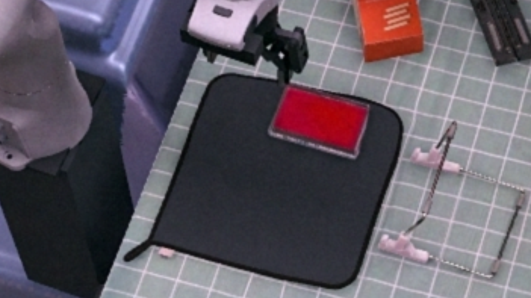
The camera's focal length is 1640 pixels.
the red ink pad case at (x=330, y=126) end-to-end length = 0.13 m.
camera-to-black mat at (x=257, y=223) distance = 2.22 m.
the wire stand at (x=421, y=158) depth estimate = 2.25 m.
